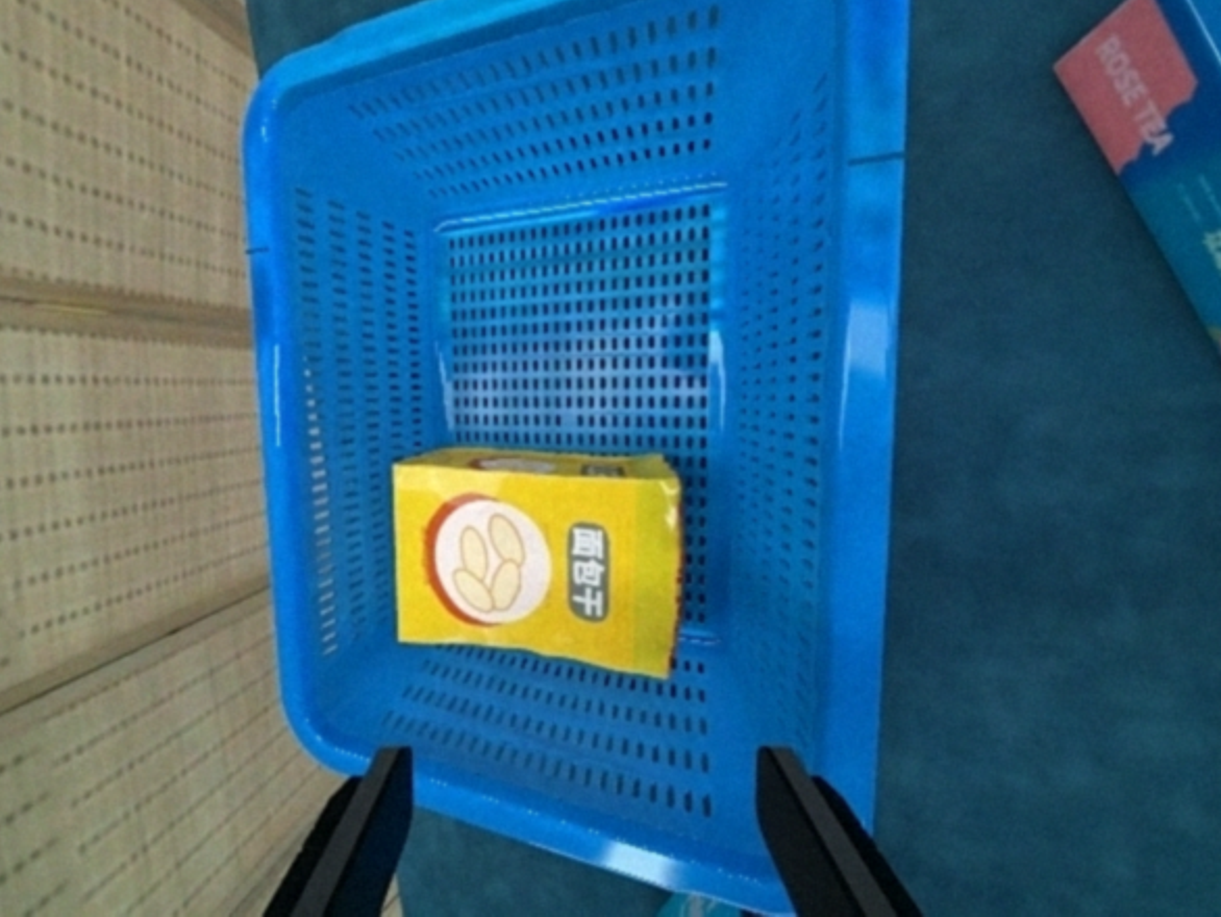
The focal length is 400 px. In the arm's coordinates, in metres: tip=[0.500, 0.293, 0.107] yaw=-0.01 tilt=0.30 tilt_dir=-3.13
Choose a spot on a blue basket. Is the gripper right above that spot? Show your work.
Blue basket: pixel (826, 3)
Spot straight below the gripper: (633, 584)
Gap right in the image: about 0.064 m
Gap up in the image: about 0.219 m
Image right, in the arm's axes = (cos(yaw), sin(yaw)) = (cos(-0.01), sin(-0.01)) = (1.000, -0.010)
Image up, in the arm's axes = (-sin(yaw), cos(yaw)) = (0.010, 1.000)
Move = gap right * image right + gap up * image up = 0.064 * (1.000, -0.010) + 0.219 * (0.010, 1.000) = (0.066, 0.218) m
Target = tip + move = (0.500, 0.293) + (0.066, 0.218) = (0.566, 0.511) m
Distance to move = sqrt(0.066^2 + 0.218^2) = 0.228 m
Lined up (within 0.02 m)? 0.228 >= 0.02, so no
